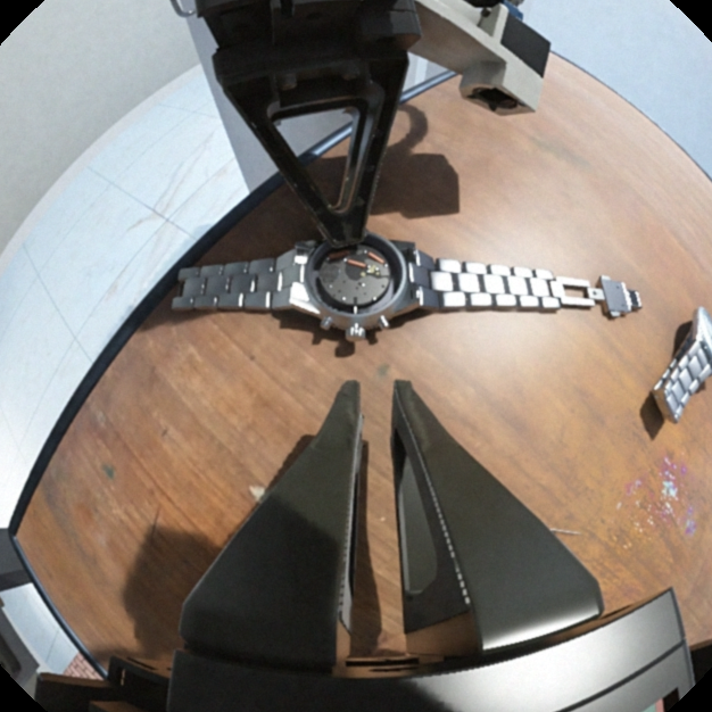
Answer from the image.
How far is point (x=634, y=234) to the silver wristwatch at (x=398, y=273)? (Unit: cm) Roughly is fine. 17 centimeters
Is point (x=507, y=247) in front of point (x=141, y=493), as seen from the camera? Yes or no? No
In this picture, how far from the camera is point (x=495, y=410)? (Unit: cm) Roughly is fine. 12 centimeters
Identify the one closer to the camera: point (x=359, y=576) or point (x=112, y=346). Point (x=359, y=576)
